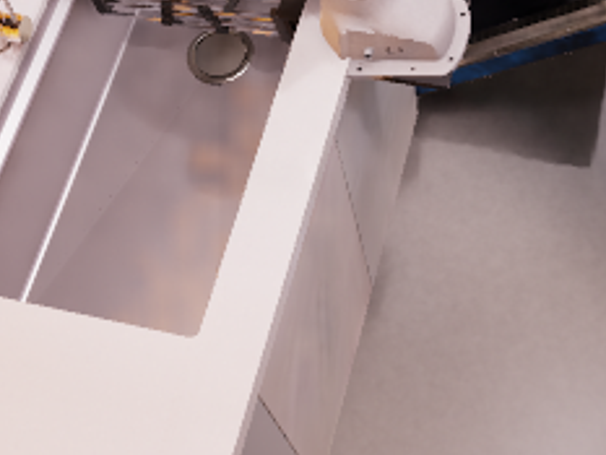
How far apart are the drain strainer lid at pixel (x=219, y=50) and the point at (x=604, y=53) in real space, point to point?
1.04 metres.

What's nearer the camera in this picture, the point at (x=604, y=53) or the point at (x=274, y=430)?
The point at (x=274, y=430).

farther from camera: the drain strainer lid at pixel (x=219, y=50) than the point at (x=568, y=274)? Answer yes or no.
No.

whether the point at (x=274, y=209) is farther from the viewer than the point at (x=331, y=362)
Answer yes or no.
No.

